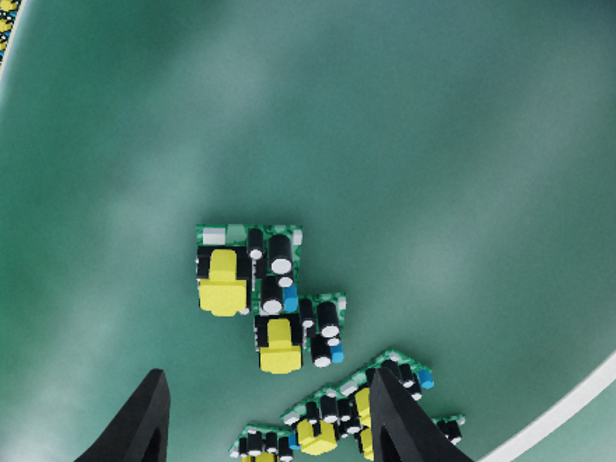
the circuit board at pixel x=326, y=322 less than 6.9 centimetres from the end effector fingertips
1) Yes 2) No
1
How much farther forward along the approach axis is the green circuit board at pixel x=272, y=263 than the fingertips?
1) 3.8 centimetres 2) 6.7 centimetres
1
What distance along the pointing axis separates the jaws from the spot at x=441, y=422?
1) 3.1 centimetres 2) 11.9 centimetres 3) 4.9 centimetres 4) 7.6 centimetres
3
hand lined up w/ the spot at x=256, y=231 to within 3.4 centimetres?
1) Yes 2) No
1
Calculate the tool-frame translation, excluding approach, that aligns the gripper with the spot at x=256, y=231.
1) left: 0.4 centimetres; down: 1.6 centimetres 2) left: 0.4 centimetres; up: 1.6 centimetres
2
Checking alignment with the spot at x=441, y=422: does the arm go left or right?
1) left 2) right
2
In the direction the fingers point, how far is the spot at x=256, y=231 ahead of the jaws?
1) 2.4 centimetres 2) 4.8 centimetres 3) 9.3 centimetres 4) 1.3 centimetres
2
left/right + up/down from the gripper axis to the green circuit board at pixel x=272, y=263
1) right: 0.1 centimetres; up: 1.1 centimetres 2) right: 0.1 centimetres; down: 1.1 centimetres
1
